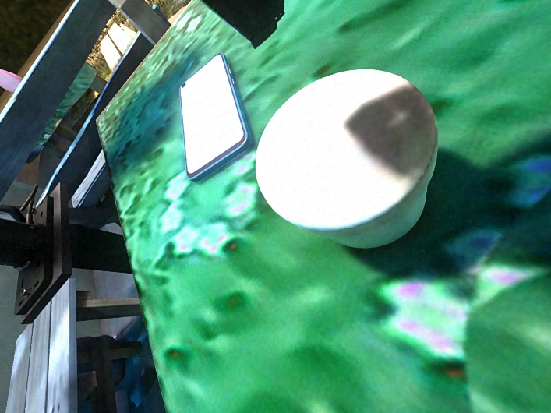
Can you tell how far the mobile phone at <200, 105> is from the camera in cm?
That's 26.2cm.
Can you tell how far the white jar at <383, 128> is from the camera in cm?
That's 8.9cm.
Can you tell how far pixel <329, 290> is from the camera in cm?
That's 14.8cm.
Can you tell how far pixel <324, 262> is from the camera in cm?
That's 15.4cm.
Can you tell how far pixel <381, 170> is from the camera in cm?
That's 8.5cm.
Can you tell how far pixel <301, 1> is from the camera in cm?
That's 24.8cm.
dist the white jar at <383, 128> to pixel <381, 170> in cm?
My estimate is 1.7cm.
